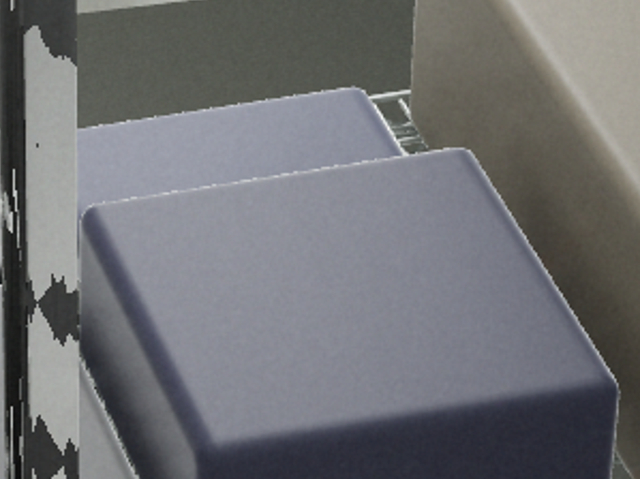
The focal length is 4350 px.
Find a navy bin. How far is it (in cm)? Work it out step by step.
Location: (437, 353)
Opposite edges: (109, 413), (581, 328)
Span in the image = sqrt((581 - 109)**2 + (413 - 328)**2) = 480 px
Real span ~ 29.6 cm
Depth = focal length * real span / span in the image = 4350 * 29.6 / 480 = 268.2 cm
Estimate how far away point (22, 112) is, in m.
1.589
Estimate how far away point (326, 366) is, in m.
2.563
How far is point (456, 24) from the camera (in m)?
2.847
